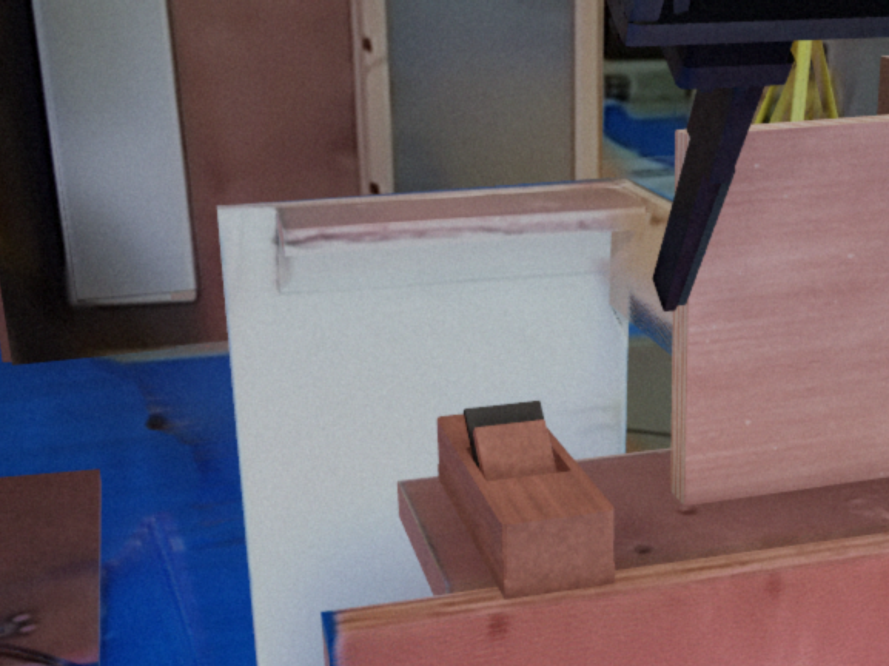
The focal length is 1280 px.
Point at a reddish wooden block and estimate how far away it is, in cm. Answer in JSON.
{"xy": [509, 520], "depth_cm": 42.7}
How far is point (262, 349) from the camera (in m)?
1.11
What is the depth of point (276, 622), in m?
1.20
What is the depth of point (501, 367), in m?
1.18
